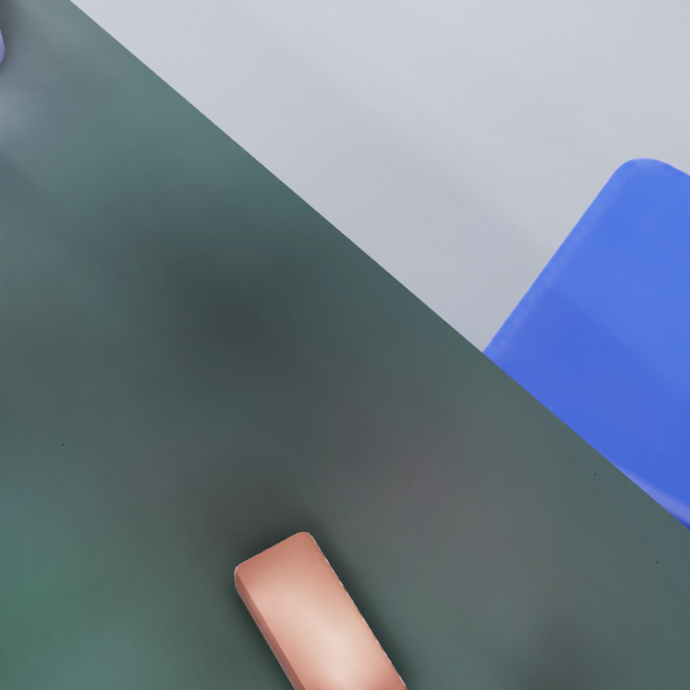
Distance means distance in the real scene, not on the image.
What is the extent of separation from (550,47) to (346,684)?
1355 mm

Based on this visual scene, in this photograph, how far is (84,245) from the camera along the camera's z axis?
69.7 cm

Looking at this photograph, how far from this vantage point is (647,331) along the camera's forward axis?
1.02 m

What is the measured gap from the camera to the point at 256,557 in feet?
1.94

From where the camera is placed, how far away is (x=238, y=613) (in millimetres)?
600

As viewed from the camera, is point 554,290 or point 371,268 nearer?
point 371,268

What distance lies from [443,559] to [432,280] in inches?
38.86

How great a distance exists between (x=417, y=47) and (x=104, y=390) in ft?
3.96

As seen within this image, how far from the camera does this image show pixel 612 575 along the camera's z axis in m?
0.61

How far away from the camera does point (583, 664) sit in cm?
59.3

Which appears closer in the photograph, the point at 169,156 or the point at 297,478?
the point at 297,478

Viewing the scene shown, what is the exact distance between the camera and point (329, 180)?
1.66 m

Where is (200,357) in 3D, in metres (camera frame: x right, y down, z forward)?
(-0.069, 0.006, 0.665)

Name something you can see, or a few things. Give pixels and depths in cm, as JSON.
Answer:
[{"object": "pinkish-red block", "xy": [300, 604], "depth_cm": 57.9}]

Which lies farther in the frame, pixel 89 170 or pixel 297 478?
pixel 89 170

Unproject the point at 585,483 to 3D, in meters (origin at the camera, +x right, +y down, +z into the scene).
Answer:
(0.112, 0.064, 0.638)

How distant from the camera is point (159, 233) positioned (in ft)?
2.30

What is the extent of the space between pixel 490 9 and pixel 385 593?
1339mm
